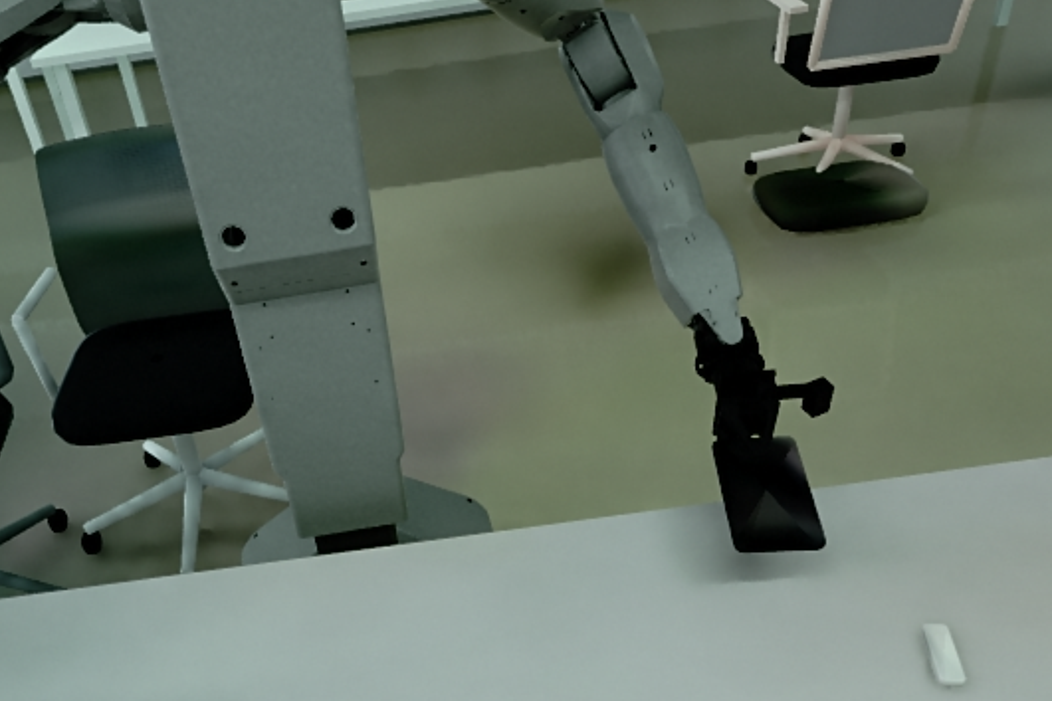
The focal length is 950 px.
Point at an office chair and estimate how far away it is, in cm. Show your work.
Pixel: (149, 385)
Edges: (67, 140), (196, 553)
Span in the image = sqrt((196 - 67)^2 + (553 - 140)^2) = 433 px
Physical span: about 103.2 cm
Distance = focal length * physical span / span in the image = 950 * 103.2 / 433 = 226.4 cm
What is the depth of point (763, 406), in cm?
114.4
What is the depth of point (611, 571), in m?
1.138
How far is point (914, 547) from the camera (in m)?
1.108
